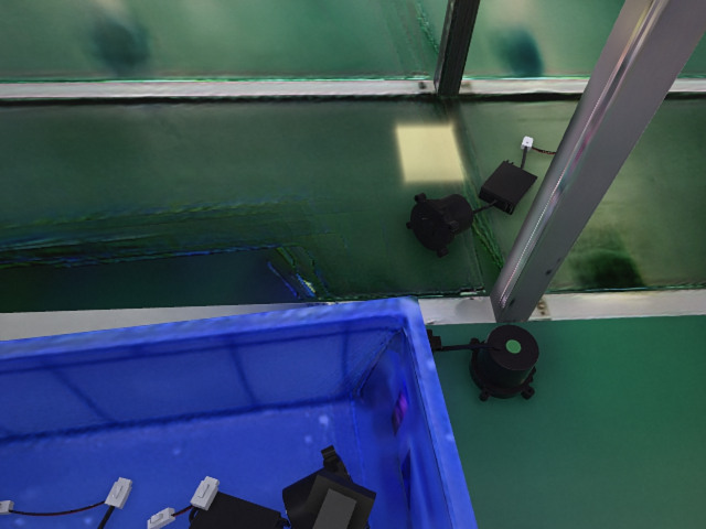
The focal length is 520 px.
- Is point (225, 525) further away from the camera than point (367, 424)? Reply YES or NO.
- NO.
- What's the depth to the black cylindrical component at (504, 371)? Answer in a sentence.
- The depth at the black cylindrical component at (504, 371) is 543mm.
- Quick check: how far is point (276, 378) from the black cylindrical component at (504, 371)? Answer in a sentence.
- A string stretched from point (276, 378) to the black cylindrical component at (504, 371) would measure 235mm.
